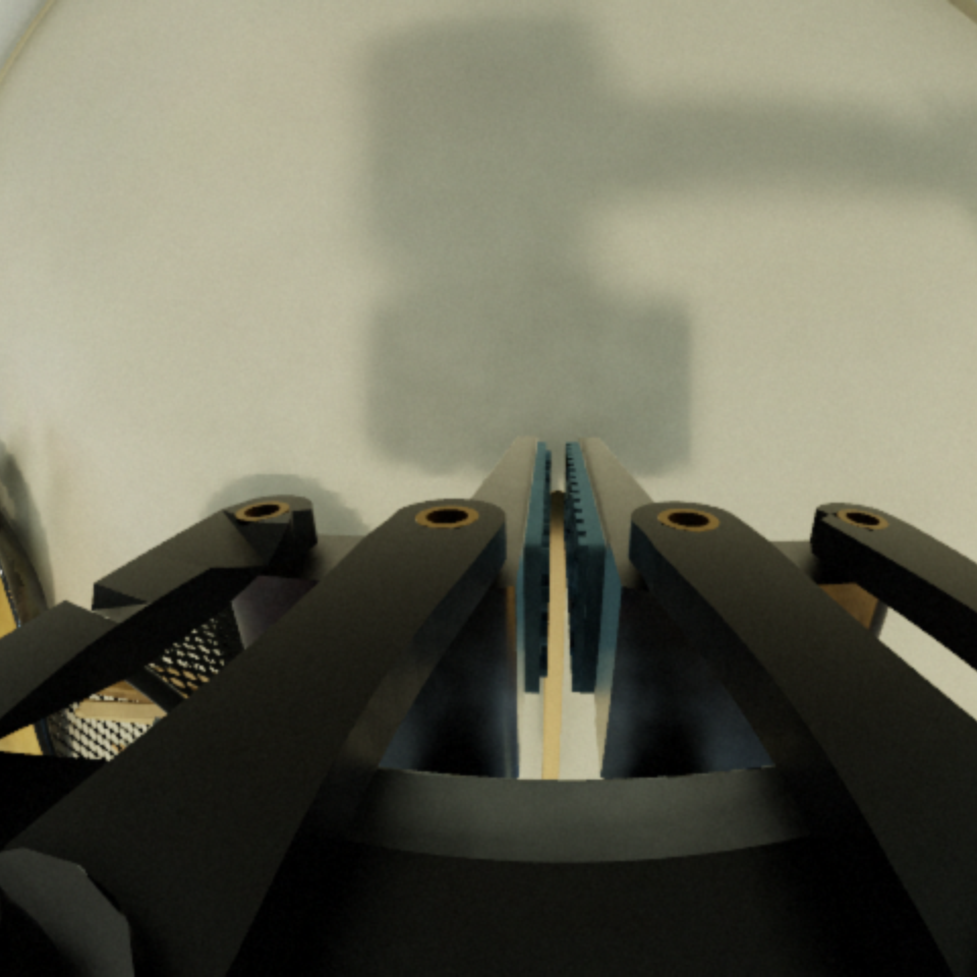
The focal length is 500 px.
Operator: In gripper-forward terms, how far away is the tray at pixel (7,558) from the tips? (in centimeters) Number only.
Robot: 1.6
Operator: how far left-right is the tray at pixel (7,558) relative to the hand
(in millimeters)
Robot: left by 275
